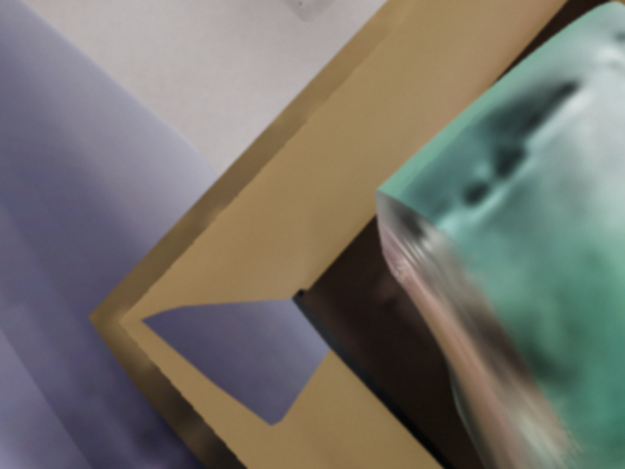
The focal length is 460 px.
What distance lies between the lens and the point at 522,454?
0.104 meters

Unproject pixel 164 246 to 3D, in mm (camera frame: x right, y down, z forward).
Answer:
(-25, 2, 86)

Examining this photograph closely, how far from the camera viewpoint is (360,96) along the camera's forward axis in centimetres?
9.8

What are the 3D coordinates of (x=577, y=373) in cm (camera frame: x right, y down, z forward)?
(4.0, 2.1, 6.3)

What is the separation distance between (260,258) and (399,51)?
6.7cm

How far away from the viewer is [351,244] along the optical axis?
0.252 meters

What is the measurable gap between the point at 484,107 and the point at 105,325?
0.078 metres

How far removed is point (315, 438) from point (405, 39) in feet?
0.319

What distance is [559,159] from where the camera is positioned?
7.1 cm

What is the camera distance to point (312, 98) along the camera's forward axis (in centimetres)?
8.5

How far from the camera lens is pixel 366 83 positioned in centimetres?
9.5

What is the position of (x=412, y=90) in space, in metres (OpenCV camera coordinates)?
(0.031, -0.043, 0.131)

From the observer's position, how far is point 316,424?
12.6 centimetres

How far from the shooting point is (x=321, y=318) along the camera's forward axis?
0.817 feet

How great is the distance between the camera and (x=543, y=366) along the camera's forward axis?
0.065 meters
